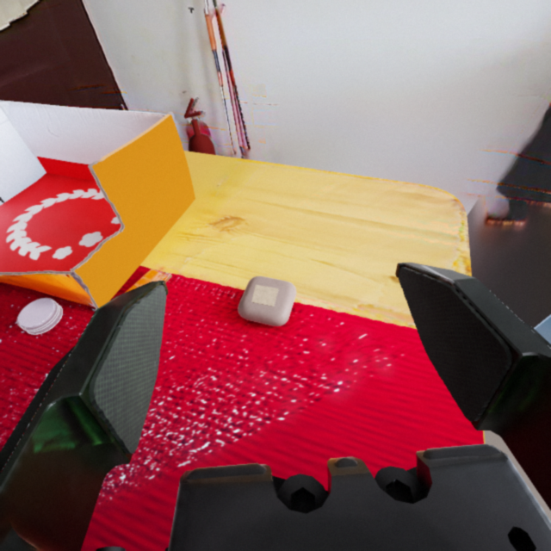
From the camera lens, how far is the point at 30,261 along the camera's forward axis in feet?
1.23

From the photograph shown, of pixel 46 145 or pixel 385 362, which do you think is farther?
pixel 46 145

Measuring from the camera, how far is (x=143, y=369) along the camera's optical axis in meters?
0.08

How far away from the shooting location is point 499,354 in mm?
64

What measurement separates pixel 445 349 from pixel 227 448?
0.21m

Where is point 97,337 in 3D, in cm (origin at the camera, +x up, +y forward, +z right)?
(-1.4, 6.9, -4.0)

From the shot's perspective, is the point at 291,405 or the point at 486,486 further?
the point at 291,405

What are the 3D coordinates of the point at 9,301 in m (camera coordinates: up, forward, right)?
(-0.030, 0.346, -0.302)

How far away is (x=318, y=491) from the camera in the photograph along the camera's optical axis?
3.2cm

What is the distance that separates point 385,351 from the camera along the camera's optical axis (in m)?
0.28

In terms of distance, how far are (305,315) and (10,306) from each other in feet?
1.08

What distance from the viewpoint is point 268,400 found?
25.9cm

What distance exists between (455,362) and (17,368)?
37.0 centimetres

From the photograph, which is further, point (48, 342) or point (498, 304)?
point (48, 342)

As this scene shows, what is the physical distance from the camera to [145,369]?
0.279 ft

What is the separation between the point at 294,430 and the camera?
0.798ft

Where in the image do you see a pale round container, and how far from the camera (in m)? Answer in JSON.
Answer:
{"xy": [44, 314], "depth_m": 0.313}

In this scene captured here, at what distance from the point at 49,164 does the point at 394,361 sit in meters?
0.58

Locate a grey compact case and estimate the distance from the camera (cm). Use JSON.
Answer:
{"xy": [277, 307], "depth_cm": 29.3}
